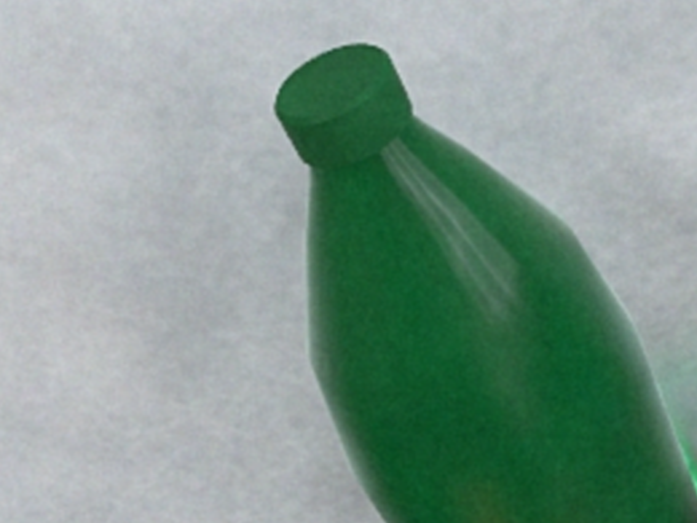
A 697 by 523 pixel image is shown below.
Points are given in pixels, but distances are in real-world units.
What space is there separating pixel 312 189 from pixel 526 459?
89mm

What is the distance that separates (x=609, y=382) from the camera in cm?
30.2

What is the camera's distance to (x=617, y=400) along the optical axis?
0.30m

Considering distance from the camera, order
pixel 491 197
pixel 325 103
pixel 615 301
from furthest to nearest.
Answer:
pixel 615 301, pixel 491 197, pixel 325 103

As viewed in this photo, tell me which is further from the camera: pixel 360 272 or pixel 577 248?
pixel 577 248

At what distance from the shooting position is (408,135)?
276 mm

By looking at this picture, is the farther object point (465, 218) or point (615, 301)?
point (615, 301)

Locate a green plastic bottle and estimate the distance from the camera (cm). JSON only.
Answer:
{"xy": [465, 441], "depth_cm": 29.1}

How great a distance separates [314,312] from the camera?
0.30 m

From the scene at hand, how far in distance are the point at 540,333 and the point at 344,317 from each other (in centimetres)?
4.9

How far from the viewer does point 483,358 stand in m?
0.28

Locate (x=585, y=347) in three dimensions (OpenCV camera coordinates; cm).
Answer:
(6.2, 2.2, 29.5)

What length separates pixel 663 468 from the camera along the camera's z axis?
330 millimetres

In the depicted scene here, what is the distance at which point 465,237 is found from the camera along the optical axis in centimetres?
27.8

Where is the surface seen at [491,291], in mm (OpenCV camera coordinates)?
(35, 7, 280)

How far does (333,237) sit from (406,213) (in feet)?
0.07

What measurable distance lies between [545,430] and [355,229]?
0.07 metres

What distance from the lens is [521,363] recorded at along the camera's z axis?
284 millimetres
